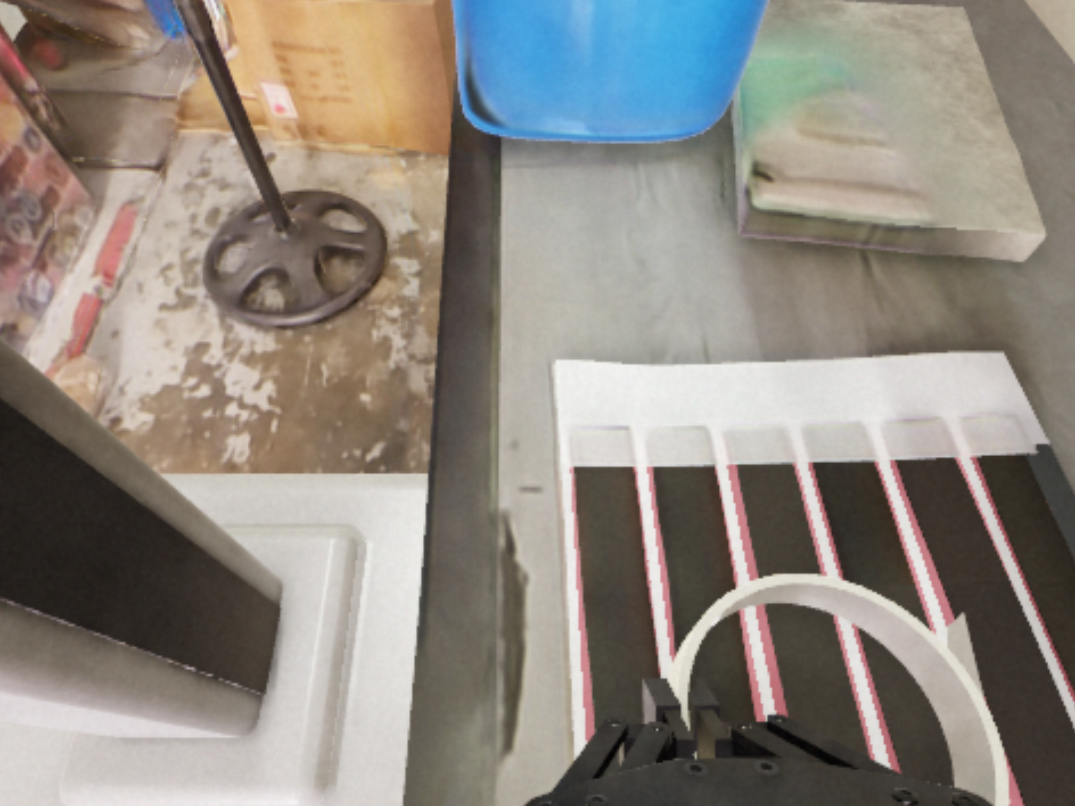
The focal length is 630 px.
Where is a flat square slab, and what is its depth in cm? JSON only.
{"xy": [841, 76], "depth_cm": 39.2}
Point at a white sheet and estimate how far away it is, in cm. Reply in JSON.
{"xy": [622, 413], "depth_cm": 29.1}
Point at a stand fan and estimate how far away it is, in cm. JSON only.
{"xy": [281, 244], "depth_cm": 140.3}
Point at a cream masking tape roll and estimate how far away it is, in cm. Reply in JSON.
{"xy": [957, 711], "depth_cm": 17.7}
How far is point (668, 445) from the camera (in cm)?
28.0
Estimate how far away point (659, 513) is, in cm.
26.4
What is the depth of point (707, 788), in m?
0.13
